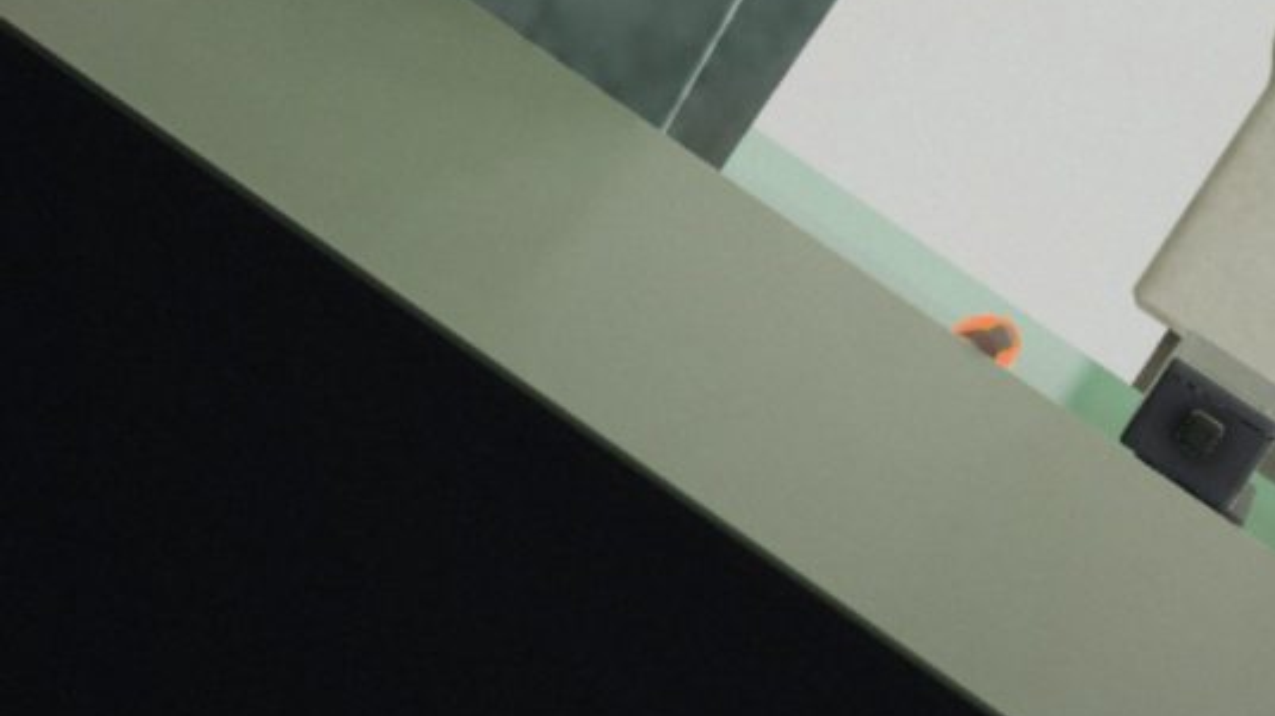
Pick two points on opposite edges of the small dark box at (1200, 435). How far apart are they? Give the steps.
Physical size ≈ 4.3 cm
Endpoints: (1143, 397), (1253, 470)
Apparent size = √((1253 − 1143)² + (470 − 397)²) = 132 px
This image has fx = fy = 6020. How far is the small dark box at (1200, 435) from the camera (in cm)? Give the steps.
Distance from the camera = focal length × physical size ÷ apparent size = 6020 × 4.3 ÷ 132 = 196.1 cm
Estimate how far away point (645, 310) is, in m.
0.911
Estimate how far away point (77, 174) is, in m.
0.809
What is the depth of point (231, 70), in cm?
88.5
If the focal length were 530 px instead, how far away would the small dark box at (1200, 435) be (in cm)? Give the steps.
Distance from the camera = focal length × physical size ÷ apparent size = 530 × 4.3 ÷ 132 = 17.3 cm
